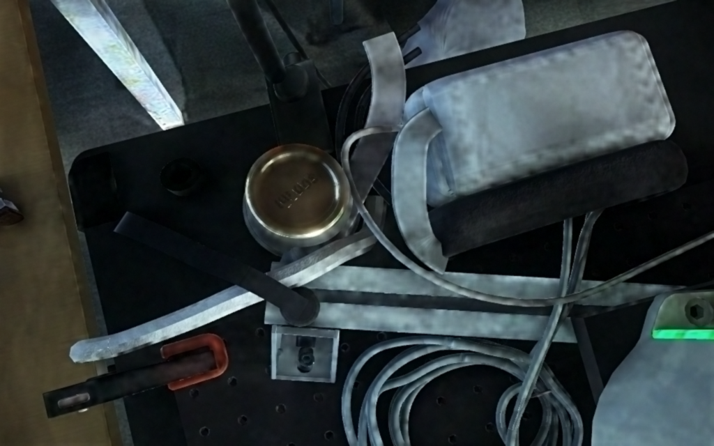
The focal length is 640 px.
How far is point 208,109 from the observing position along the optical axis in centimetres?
129.3

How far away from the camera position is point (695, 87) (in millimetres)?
467

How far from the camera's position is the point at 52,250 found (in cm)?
51.8

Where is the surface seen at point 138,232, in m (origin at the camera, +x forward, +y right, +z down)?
(0.415, -0.142, 0.006)

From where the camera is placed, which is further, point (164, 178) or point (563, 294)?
point (164, 178)

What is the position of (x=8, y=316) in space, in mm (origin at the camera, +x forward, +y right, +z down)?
(510, -278, 74)

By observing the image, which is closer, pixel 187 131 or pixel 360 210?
pixel 360 210

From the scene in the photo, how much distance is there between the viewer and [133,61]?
37.93 inches

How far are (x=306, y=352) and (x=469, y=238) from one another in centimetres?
12.8

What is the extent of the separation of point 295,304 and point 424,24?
0.99 meters

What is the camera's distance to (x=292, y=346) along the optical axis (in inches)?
16.29

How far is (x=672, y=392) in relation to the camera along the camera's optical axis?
31.4cm

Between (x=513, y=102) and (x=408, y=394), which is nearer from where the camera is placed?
(x=513, y=102)

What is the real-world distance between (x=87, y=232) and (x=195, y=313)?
0.377 ft

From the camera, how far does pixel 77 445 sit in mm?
498

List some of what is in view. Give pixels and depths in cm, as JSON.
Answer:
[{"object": "grey cable", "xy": [546, 386], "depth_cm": 39.7}, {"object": "metal cup", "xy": [277, 187], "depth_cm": 37.3}, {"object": "curved white strip", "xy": [102, 350], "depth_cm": 40.9}, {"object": "black hollow cylinder", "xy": [192, 187], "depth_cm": 43.0}, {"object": "dark flat strip", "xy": [160, 237], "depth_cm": 40.3}]

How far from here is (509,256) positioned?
1.420 feet

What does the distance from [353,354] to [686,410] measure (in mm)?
198
